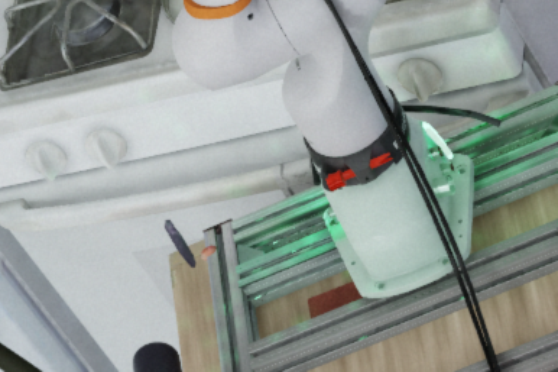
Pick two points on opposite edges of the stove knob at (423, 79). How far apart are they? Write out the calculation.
Real size ≈ 5.8 cm
Edges: (404, 60), (436, 92)
Size in the image = √((436 - 404)² + (92 - 60)²) = 45 px
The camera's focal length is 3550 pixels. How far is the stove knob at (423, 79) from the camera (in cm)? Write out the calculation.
Depth = focal length · real size / size in the image = 3550 · 5.8 / 45 = 457.6 cm
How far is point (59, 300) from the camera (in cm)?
483.7
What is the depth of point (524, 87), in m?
4.308
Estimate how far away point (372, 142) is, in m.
4.062
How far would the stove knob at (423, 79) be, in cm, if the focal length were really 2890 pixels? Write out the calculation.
Depth = focal length · real size / size in the image = 2890 · 5.8 / 45 = 372.5 cm
